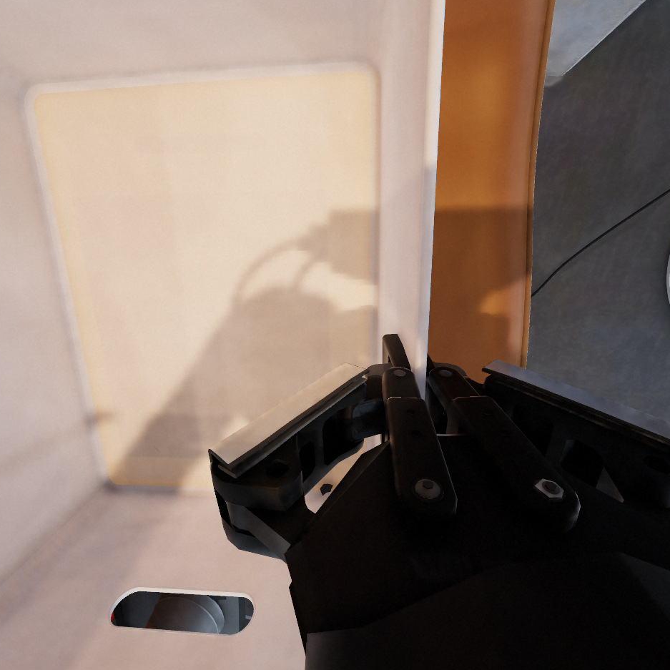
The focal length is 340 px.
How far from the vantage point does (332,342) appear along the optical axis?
28.8cm

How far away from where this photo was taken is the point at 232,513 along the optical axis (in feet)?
0.278

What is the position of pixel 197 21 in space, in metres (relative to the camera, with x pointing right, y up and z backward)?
(-0.079, 0.180, -0.198)

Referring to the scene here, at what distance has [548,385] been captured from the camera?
0.109 meters

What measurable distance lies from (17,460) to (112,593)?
12.3 centimetres

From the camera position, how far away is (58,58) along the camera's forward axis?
226 mm

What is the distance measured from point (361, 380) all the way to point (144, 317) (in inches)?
9.96

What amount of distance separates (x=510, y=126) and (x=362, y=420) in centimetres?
23.3

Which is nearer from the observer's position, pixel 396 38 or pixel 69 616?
pixel 396 38

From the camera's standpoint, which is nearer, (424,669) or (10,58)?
(424,669)

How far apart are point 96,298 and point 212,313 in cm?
10.3

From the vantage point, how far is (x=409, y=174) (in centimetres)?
13.2

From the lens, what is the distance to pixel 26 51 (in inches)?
8.60

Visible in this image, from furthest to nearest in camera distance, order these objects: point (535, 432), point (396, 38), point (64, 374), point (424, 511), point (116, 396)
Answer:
1. point (116, 396)
2. point (64, 374)
3. point (396, 38)
4. point (535, 432)
5. point (424, 511)

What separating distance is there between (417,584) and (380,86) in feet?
0.911

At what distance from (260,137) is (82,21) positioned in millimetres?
111

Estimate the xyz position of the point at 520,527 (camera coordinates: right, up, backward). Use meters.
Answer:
(0.038, -0.040, -0.070)

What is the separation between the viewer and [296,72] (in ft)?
0.793

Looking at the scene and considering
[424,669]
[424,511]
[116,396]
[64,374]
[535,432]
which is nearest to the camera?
[424,669]

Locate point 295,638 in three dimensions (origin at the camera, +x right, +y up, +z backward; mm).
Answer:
(-25, -192, -213)

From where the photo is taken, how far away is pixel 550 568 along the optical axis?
0.130 ft

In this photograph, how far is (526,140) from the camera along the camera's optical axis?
0.238m

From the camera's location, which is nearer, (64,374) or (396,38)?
(396,38)
